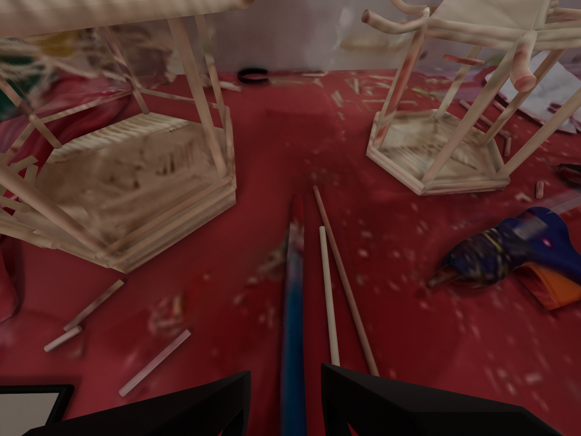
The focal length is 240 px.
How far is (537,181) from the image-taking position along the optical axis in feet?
0.76

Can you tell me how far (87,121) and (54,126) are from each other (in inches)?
1.26

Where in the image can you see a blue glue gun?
[541, 239]

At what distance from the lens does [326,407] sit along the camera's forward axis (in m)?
0.08

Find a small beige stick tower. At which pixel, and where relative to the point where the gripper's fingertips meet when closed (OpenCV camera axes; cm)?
(435, 151), offset (15.9, -14.1, 15.9)

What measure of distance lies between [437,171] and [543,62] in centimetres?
12.9

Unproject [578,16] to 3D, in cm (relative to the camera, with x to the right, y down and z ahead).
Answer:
(19.0, -13.3, 15.6)

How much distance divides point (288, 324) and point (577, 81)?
52.4 cm

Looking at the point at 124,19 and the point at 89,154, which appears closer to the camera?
the point at 124,19

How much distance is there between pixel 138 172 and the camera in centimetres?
22.7

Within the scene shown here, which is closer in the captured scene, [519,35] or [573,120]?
[519,35]

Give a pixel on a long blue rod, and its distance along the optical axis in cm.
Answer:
(291, 380), 13.2 cm

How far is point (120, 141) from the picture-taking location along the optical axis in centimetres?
25.4

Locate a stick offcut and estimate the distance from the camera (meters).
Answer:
(94,304), 0.158 meters

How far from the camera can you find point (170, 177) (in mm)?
223

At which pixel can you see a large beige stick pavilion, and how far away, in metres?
(179,167), 0.231 metres

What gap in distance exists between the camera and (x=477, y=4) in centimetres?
14.7

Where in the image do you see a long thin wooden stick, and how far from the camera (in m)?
[332, 331], 0.150 m

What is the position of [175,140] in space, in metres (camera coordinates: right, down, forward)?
(-0.125, -0.084, 0.256)

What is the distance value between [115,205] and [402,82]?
10.22 inches

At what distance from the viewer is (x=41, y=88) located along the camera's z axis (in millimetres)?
303

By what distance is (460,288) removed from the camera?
6.61 inches

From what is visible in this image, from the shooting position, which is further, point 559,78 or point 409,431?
point 559,78
